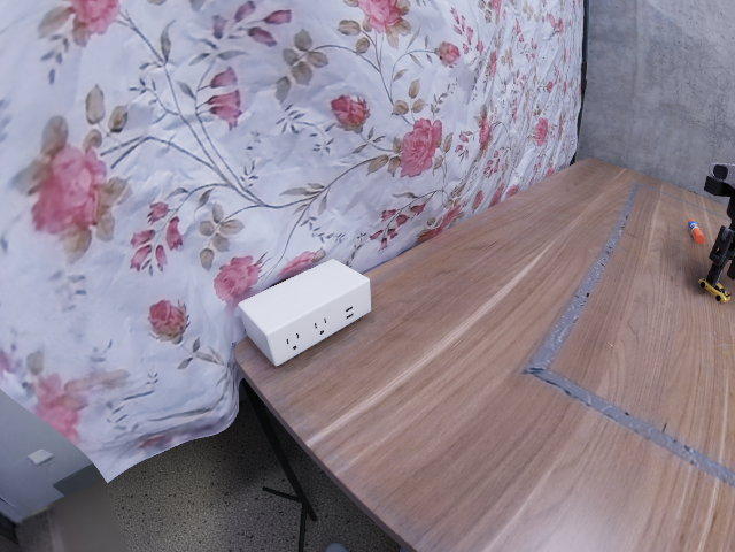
Which would the camera see as farther away: the white socket box at (307, 306) or the surface at (583, 257)?
Answer:
The surface at (583, 257).
What distance is the surface at (711, 82) from the camera at (cm)?
Answer:
67.0 centimeters.
Is the camera more than 100 centimeters away from the surface at (708, 247)? (yes/no)
Answer:
No.
For this image, determine the depth of the surface at (487, 332). Use cm.
Answer:
38.6 centimeters.
What's the camera's distance to the surface at (677, 344) (cm)?
Answer:
32.7 centimeters.
